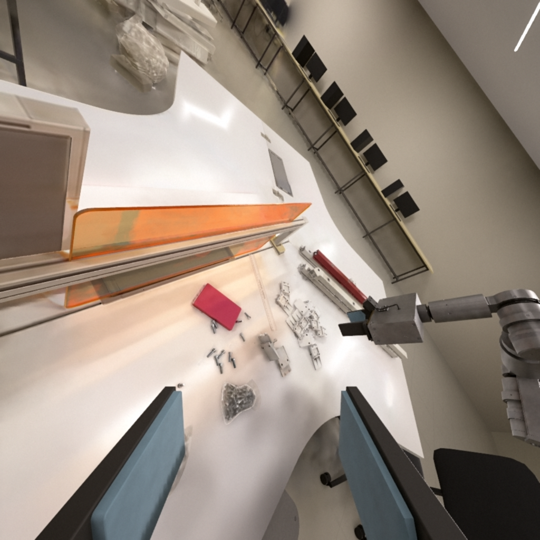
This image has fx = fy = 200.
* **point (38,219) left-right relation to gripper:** left
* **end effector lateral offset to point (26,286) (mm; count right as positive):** -287
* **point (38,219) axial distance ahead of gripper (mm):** 221
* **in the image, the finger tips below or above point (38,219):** below
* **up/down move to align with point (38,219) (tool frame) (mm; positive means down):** -110
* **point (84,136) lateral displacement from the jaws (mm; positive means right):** -201
